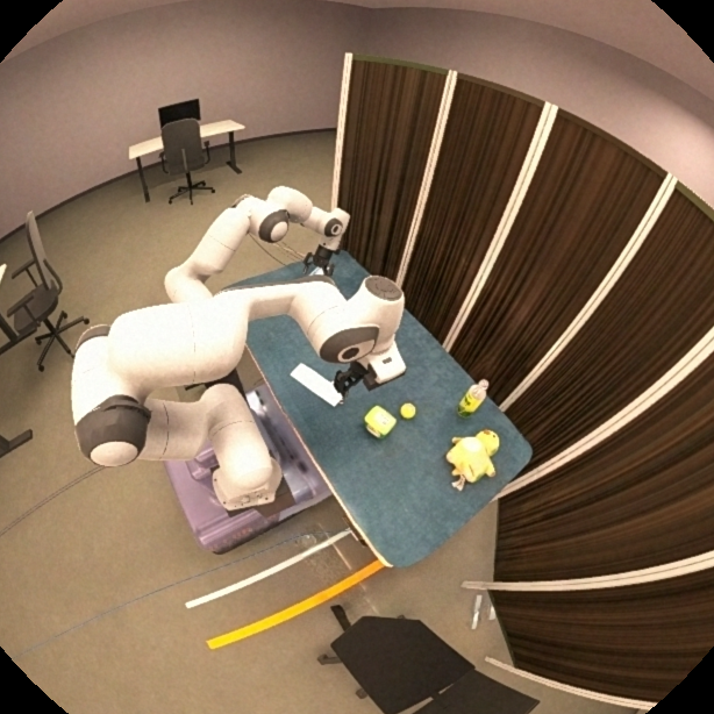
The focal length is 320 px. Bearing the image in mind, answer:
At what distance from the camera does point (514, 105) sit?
83.8cm

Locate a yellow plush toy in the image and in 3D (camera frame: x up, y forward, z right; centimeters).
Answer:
(463,457), at (-32.1, 93.9, 33.9)

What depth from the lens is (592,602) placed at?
0.536 m

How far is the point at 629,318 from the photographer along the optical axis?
2.520ft

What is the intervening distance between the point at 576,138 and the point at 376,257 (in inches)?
48.56

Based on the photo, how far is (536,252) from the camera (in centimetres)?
112.3

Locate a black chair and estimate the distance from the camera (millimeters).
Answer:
(394,671), 753 millimeters

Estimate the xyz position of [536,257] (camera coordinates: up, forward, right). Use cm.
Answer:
(41.4, 113.4, 75.0)

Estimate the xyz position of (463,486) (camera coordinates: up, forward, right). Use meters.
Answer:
(-0.436, 0.966, 0.357)

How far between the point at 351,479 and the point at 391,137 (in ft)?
4.606

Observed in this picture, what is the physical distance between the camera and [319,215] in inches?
47.18

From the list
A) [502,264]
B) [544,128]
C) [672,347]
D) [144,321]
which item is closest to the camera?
[144,321]

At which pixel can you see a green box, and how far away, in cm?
[376,426], 99.8 cm

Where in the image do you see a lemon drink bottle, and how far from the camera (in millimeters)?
(470,406), 1045 millimeters

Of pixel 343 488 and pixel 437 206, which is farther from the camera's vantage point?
pixel 437 206

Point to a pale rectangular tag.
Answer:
(321, 385)

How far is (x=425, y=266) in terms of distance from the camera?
1.712 metres

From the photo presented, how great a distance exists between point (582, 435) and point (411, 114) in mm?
1469

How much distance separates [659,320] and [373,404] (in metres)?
1.001

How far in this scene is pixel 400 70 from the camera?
923mm

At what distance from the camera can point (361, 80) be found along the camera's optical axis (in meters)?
0.965

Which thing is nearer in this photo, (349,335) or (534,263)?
(349,335)
